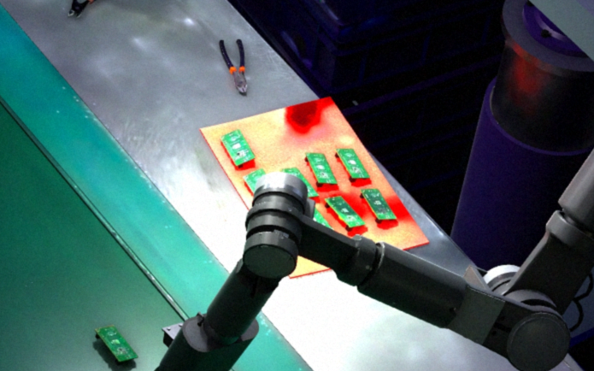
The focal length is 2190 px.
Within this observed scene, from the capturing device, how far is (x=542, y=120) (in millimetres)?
2860

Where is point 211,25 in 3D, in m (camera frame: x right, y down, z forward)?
(-0.119, -0.222, 3.037)

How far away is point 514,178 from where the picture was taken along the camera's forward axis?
9.614 feet

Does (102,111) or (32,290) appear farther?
(102,111)

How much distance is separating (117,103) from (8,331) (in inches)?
16.38

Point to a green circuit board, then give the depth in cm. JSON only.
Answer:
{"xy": [379, 212], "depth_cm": 279.4}

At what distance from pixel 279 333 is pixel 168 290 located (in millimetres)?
149

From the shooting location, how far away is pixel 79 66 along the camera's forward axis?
2.95m

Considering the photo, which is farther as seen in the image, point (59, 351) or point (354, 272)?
point (59, 351)

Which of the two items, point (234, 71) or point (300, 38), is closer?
point (234, 71)

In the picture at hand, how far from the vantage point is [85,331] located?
2633mm

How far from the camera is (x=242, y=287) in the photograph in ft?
7.39

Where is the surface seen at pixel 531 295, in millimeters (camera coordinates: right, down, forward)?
(254, 119, 2375)

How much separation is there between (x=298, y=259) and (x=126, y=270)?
0.22m

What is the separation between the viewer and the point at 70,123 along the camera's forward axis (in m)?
2.87

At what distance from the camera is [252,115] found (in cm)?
291.9

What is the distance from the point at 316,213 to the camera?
2.78 meters

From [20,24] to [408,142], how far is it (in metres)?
0.68

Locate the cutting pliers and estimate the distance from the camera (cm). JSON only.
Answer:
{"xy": [243, 83], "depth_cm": 295.0}
